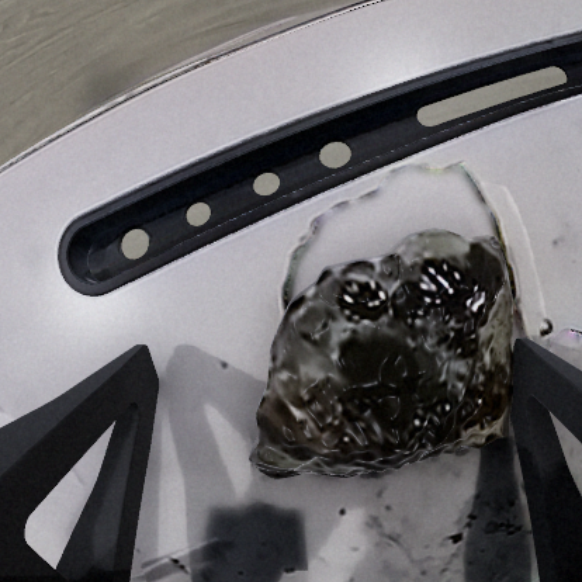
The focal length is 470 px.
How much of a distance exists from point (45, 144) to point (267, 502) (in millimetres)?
126

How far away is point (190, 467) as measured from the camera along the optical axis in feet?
0.395

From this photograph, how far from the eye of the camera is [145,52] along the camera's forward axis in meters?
0.391

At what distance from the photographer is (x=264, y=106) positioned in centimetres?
12.4

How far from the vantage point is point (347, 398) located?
96 mm

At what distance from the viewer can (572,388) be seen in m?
0.077

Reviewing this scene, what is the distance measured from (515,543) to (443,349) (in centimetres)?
7.2

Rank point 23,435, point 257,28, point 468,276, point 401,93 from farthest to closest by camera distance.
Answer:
1. point 257,28
2. point 401,93
3. point 468,276
4. point 23,435

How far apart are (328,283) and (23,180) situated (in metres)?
0.102

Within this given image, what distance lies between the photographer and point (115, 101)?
0.127m

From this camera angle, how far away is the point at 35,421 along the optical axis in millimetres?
72

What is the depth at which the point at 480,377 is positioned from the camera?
0.101m

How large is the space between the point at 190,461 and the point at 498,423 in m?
0.081

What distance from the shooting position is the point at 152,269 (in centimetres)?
12.3

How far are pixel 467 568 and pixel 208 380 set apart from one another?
93 mm

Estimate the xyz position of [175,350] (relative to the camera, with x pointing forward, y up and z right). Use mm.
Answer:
(122, -16, -31)

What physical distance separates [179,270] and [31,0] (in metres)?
0.510

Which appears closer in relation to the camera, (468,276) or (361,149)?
(468,276)

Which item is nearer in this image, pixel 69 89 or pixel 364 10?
pixel 364 10

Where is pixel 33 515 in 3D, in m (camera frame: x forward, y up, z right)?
(0.123, -0.072, -0.084)

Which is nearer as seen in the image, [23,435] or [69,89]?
[23,435]

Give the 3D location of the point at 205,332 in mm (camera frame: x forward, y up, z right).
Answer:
(122, -11, -22)

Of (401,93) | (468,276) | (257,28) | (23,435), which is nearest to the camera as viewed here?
(23,435)
